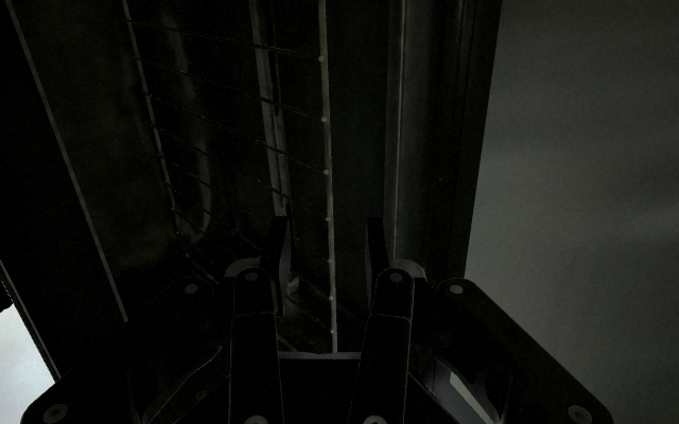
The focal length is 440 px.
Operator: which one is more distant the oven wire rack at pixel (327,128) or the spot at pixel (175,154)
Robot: The spot at pixel (175,154)
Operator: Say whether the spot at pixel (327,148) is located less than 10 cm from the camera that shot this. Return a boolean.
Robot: False
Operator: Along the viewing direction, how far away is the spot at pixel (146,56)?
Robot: 33.5 cm
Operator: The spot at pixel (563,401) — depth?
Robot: 10.4 cm
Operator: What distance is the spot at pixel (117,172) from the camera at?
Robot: 35.1 cm
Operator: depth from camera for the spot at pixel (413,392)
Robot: 10.9 cm
